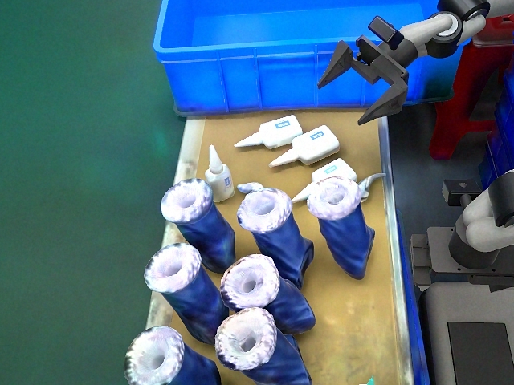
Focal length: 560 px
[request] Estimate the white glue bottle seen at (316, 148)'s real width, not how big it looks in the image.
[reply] 3 inches.
